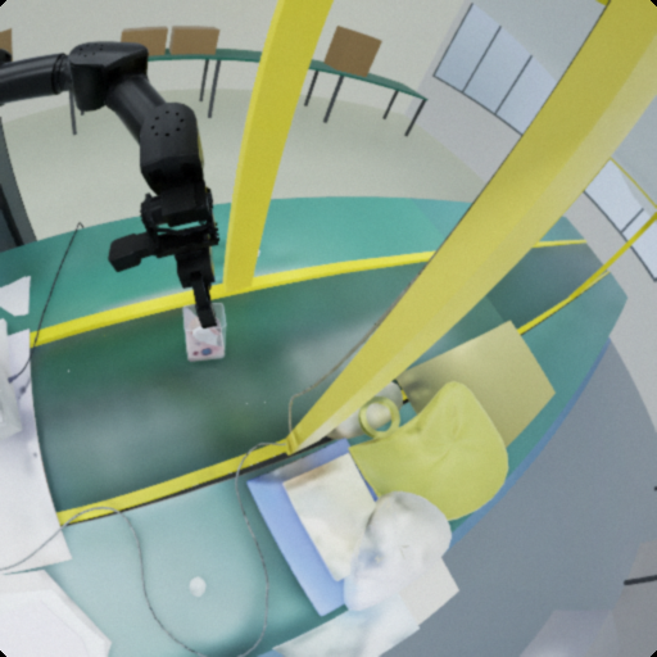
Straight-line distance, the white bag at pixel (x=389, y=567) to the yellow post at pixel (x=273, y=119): 859mm.
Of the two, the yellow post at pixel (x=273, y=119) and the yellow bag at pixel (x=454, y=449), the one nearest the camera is the yellow post.
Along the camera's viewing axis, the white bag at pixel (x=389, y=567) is 500mm out.
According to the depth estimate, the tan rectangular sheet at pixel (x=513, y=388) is 942mm from the camera.
